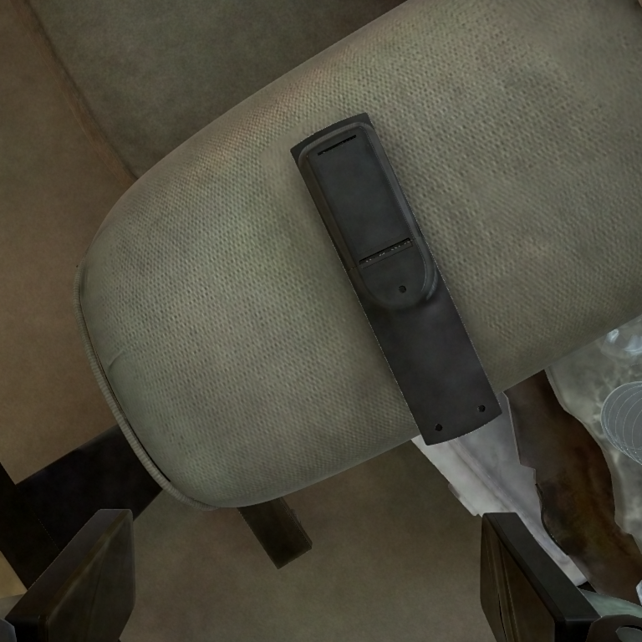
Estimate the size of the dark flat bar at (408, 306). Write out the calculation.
Real span ≈ 19.1 cm
Endpoints: (326, 127), (467, 433)
Span in pixels = √((467 − 326)² + (433 − 127)²) = 337 px
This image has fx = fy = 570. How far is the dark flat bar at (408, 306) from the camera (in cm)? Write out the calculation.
Distance from the camera = focal length × real span ÷ span in pixels = 570 × 19.1 ÷ 337 = 32.3 cm
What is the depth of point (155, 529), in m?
1.123
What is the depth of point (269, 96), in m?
0.402
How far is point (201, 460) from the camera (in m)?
0.370
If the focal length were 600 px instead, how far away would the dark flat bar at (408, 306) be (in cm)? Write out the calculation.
Distance from the camera = focal length × real span ÷ span in pixels = 600 × 19.1 ÷ 337 = 34.0 cm
